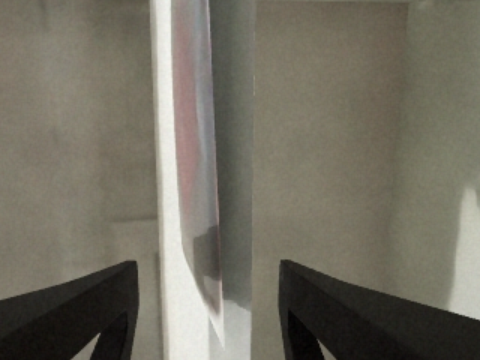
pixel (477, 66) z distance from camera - 340 millimeters
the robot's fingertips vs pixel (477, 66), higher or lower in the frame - Lower
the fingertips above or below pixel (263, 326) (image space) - Above
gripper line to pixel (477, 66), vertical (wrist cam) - 45 millimeters up
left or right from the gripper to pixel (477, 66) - Right
